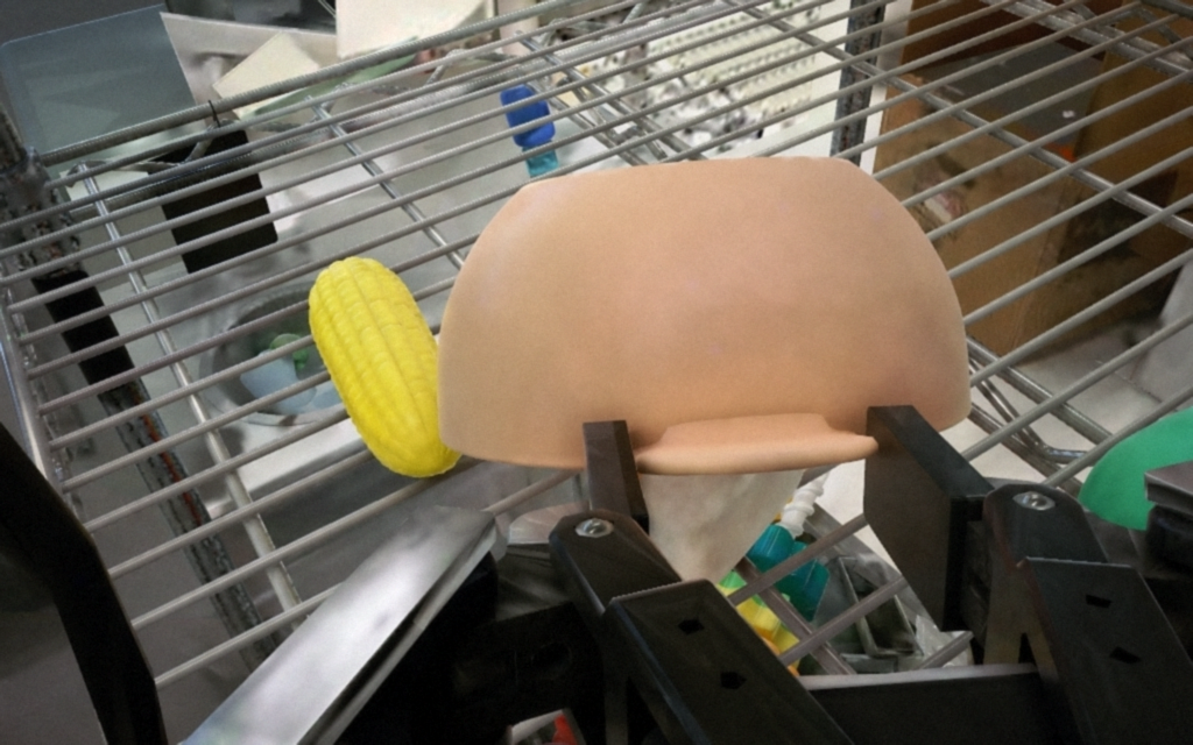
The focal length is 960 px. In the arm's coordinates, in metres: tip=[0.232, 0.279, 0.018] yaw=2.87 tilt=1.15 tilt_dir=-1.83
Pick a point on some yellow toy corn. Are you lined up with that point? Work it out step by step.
Yellow toy corn: pixel (351, 339)
Where the gripper would land if lowered straight down: (723, 691)
Offset right in the image ≈ -0.093 m
Offset up in the image ≈ 0.102 m
Image right, in the arm's axes = (cos(yaw), sin(yaw)) = (cos(2.87), sin(2.87)) = (-0.963, 0.268)
Image up, in the arm's axes = (-sin(yaw), cos(yaw)) = (-0.268, -0.963)
Move = offset right * image right + offset up * image up = -0.093 * (-0.963, 0.268) + 0.102 * (-0.268, -0.963) = (0.062, -0.123) m
Goal = tip + move = (0.232, 0.279) + (0.062, -0.123) = (0.294, 0.156) m
Length of the move = sqrt(0.062^2 + (-0.123)^2) = 0.138 m
Lined up (within 0.02 m)? 0.138 >= 0.02, so no
